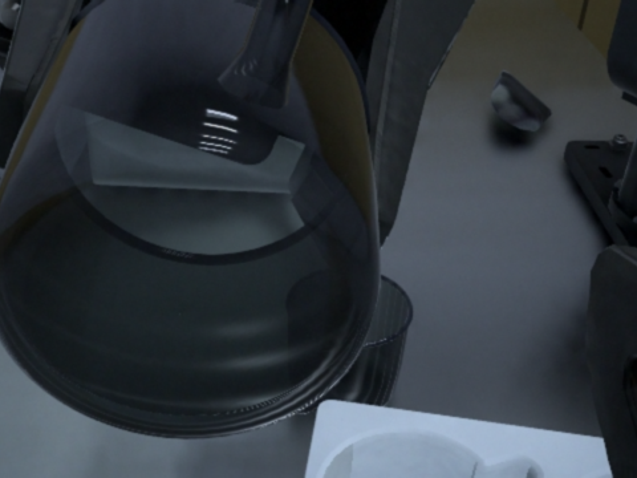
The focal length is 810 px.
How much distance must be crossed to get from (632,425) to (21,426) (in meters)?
0.307

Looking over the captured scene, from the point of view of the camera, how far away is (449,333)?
1.360 feet

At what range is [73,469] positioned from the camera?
1.083ft

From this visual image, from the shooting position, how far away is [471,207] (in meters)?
0.518

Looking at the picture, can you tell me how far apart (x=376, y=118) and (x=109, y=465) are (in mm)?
246

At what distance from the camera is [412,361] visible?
396 millimetres

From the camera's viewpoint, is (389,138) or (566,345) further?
(566,345)

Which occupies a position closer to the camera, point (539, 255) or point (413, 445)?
point (413, 445)

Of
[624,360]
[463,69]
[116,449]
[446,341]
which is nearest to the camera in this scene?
[624,360]

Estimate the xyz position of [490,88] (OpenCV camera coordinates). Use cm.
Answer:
(14.1, -12.4, 67.8)

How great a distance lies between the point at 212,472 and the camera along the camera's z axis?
1.094 feet

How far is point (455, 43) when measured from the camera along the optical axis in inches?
30.02

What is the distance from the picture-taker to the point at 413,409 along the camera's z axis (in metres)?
0.369

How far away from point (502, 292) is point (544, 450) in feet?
0.575

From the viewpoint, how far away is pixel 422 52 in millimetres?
149

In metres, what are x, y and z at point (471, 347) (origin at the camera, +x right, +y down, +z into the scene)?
(0.076, 0.054, 0.407)

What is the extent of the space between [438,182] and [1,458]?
32.4 centimetres

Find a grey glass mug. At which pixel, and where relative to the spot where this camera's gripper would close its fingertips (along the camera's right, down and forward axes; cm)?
(149, 264), offset (-1.1, -0.3, -1.4)
